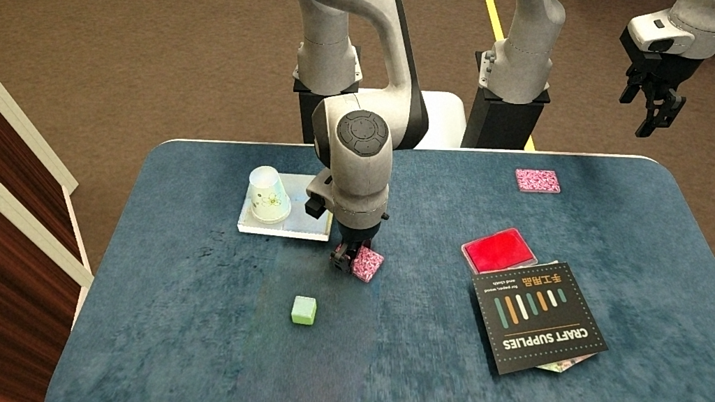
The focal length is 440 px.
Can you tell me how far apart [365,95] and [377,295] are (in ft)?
1.212

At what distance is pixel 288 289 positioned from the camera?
2.697ft

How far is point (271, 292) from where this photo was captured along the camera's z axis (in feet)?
2.683

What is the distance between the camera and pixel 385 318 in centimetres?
79.4

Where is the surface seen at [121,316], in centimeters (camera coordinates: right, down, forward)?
(-41.9, 20.5, 78.4)

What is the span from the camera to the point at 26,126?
5.155ft

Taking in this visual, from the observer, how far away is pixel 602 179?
1002 millimetres

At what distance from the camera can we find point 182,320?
782 millimetres

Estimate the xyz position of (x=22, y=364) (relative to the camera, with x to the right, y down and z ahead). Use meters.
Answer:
(-0.904, 0.442, 1.193)

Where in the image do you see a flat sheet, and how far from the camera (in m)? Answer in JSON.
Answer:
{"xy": [562, 366], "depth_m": 0.724}

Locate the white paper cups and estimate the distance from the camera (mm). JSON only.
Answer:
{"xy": [274, 198], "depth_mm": 832}

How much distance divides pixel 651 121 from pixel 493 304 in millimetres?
419

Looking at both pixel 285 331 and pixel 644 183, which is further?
pixel 644 183

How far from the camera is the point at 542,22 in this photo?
97.9 cm

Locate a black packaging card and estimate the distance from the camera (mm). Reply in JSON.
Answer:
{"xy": [535, 335], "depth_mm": 750}

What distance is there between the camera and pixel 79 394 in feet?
2.316

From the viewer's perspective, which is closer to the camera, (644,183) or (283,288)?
(283,288)

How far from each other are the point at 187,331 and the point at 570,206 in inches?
31.78

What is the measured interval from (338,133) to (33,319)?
120.5cm
